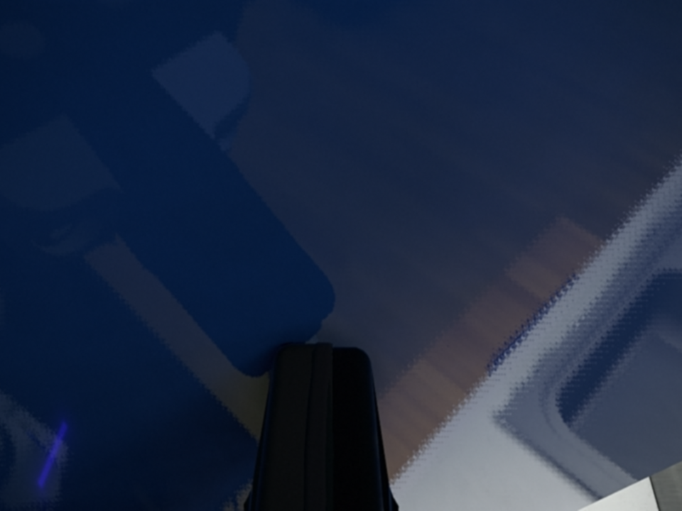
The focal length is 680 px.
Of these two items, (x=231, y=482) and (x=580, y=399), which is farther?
(x=580, y=399)

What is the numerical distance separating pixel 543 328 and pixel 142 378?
2.42 inches

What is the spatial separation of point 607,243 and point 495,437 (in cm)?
6.0

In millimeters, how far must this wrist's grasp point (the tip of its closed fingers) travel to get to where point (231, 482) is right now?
27

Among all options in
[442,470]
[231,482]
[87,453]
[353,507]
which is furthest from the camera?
[442,470]

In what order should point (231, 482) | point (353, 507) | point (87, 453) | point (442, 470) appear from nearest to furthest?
point (353, 507) → point (87, 453) → point (231, 482) → point (442, 470)

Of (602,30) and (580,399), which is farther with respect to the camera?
(580,399)

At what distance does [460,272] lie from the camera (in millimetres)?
80

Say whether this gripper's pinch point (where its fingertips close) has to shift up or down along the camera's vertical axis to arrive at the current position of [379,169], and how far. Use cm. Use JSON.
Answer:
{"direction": "up", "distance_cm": 2.6}

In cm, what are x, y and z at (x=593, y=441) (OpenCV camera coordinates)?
(6.5, 4.8, 17.5)

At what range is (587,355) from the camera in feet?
0.397

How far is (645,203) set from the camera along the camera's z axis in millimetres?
85

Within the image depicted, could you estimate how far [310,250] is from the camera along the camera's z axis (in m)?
0.064

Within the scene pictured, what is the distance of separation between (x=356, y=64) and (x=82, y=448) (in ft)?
0.172

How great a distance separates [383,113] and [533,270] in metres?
0.041

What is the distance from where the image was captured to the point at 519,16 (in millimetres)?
53

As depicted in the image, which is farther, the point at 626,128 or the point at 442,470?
the point at 442,470

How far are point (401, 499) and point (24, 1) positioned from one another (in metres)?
0.128

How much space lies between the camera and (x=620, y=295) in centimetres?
10.6

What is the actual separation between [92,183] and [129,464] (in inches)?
1.82

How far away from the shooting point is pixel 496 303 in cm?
9.0

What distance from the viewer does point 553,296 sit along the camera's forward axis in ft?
0.313

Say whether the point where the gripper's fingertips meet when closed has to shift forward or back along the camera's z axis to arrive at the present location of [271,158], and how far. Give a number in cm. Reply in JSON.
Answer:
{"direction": "back", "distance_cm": 2.7}

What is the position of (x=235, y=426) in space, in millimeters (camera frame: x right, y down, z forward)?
(-13, 22, 86)

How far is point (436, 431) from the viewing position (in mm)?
119

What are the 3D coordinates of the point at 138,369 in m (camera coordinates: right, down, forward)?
(-0.020, 0.011, 0.068)

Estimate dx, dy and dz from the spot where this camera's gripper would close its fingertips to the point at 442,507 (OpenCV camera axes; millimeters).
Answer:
(26, 41, 82)
